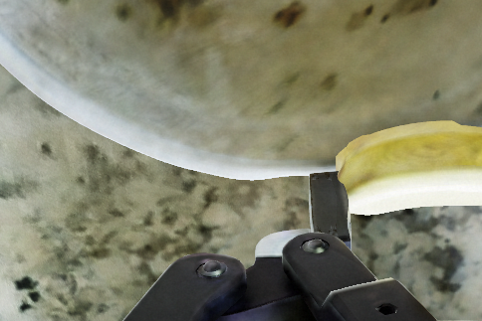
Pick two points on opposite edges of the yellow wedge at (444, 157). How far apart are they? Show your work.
Real span ≈ 2.1 cm
Opposite edges: (441, 121), (448, 205)
Apparent span = √((448 − 441)² + (205 − 121)²) = 84 px
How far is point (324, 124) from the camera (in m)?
0.19
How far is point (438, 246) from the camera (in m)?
0.27
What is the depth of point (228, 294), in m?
0.11
